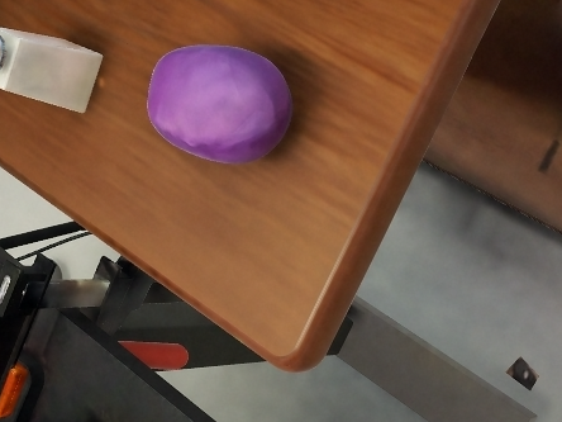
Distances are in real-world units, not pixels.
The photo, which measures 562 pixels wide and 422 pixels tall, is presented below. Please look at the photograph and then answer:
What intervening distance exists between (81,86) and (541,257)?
0.758m

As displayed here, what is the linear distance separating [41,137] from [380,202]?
0.744ft

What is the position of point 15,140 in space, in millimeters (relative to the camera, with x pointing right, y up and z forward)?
(-158, 42, 599)

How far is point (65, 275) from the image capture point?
1.618 metres

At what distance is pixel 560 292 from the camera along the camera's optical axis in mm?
1160

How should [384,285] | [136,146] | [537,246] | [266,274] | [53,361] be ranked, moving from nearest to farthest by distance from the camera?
[266,274] < [136,146] < [53,361] < [537,246] < [384,285]

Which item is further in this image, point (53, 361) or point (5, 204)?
point (5, 204)

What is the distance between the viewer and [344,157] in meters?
0.473

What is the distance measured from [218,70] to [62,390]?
0.271 meters

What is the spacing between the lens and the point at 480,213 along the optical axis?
1225 millimetres

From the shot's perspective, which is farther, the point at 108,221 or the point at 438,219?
the point at 438,219

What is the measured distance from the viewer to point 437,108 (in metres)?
0.458

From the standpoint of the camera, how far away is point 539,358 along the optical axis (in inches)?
45.94

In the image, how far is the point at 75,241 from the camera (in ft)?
5.287

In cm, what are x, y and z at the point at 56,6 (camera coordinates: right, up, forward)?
(-13.2, 11.9, 58.9)

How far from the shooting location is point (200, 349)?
0.974 meters

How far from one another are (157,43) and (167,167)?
0.069 metres
